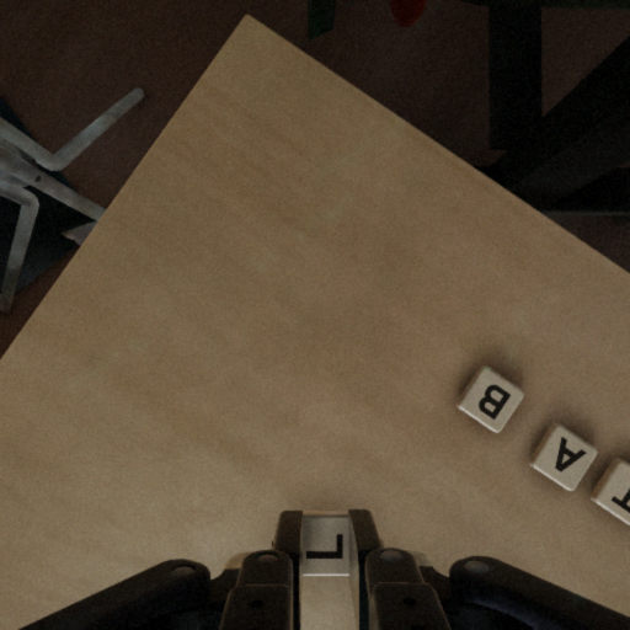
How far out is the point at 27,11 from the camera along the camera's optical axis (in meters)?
0.960

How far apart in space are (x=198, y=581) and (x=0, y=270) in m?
0.987

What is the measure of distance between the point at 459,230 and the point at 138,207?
0.124 metres

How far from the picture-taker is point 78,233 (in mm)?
941

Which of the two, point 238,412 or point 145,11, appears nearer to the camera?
point 238,412

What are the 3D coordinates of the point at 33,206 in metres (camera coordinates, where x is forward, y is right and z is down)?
(0.659, -0.347, -0.134)

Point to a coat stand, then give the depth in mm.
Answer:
(21, 174), 534 mm

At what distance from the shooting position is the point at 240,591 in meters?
0.099

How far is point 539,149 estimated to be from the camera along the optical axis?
622 millimetres

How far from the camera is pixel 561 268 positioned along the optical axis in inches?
8.13

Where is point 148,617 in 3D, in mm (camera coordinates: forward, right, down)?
(105, -33, 60)

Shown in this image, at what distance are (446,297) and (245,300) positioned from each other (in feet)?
0.253

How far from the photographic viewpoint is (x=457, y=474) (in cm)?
20.3

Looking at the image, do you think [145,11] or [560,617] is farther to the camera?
[145,11]

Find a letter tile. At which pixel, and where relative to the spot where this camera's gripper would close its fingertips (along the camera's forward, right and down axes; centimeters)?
(480, 400), offset (3.1, 5.8, -3.9)

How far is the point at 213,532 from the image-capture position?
0.658 feet

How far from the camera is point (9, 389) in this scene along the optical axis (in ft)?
0.661

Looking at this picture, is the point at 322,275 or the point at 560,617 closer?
the point at 560,617

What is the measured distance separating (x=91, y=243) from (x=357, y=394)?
117 mm
